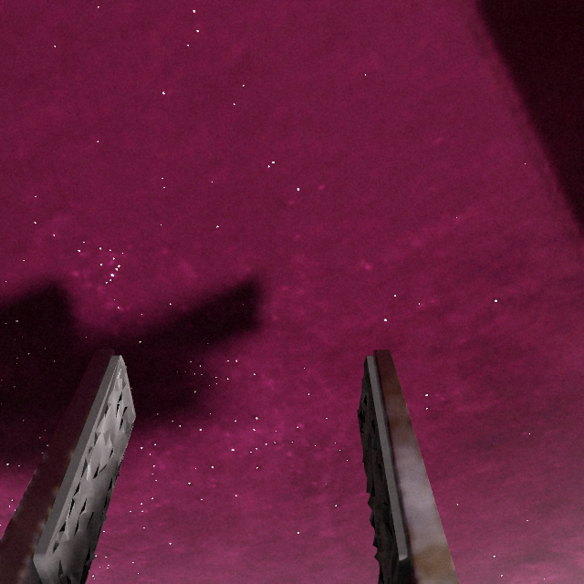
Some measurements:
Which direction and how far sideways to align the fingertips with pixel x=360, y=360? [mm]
Right 38 mm
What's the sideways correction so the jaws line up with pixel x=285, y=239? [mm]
Right 10 mm
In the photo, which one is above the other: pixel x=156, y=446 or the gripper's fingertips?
The gripper's fingertips
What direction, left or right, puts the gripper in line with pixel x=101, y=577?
Left
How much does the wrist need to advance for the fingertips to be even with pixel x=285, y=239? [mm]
Approximately 57 mm
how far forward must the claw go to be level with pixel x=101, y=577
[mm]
Approximately 50 mm
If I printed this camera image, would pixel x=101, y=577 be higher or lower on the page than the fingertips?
Lower
